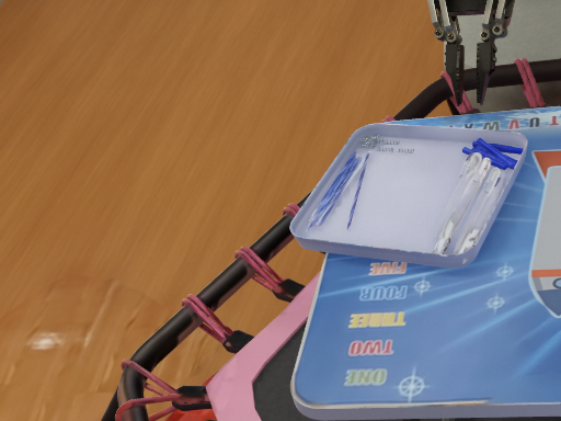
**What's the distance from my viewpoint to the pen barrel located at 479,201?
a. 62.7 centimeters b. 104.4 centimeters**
b

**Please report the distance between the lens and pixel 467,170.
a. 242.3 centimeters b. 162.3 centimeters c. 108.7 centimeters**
c

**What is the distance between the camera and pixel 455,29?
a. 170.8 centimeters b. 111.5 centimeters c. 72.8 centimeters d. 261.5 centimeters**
b

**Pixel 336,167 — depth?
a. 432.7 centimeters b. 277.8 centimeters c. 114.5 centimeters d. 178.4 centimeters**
c

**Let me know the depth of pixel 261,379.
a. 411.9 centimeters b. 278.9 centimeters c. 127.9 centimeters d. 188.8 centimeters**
c

